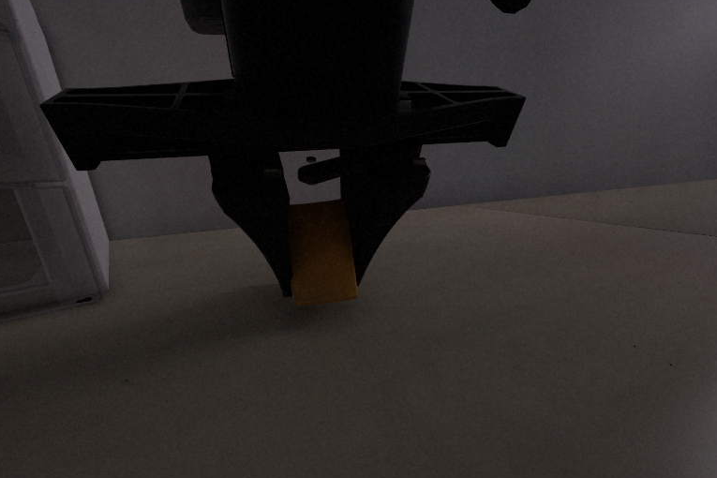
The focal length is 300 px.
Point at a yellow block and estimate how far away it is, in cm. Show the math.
Location: (329, 242)
Opposite edges: (314, 202), (325, 302)
Apparent span = sqrt((325 - 314)^2 + (302 - 202)^2) = 101 px
Actual span ≈ 5.0 cm
Distance from the camera = focal length * actual span / apparent span = 300 * 5.0 / 101 = 14.9 cm
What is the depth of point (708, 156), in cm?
82.6
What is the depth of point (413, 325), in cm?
14.6
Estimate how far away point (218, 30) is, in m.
0.143
